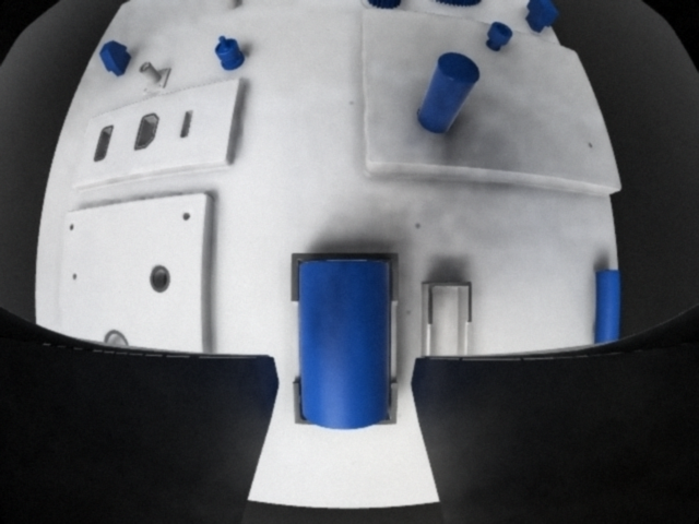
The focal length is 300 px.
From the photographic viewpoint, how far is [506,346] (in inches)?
4.89

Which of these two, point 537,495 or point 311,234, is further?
point 311,234

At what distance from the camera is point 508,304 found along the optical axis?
12.6 cm

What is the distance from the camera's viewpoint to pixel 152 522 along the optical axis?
0.020 m

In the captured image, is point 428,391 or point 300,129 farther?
point 300,129

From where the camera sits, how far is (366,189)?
13.1 centimetres

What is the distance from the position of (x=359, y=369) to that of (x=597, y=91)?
0.841 feet

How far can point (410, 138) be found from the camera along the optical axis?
11.9cm

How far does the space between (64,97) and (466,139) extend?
320 mm

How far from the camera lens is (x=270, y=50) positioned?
139 mm

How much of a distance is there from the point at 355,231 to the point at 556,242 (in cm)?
10.4

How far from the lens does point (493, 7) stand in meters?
0.144

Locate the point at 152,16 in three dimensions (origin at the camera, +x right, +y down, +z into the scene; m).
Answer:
(-0.161, -0.201, 0.146)

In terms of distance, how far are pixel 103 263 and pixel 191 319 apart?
0.214 feet

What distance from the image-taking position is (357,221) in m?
0.129

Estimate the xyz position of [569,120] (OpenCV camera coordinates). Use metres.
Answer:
(0.122, -0.078, 0.121)

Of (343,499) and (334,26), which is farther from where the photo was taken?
(334,26)
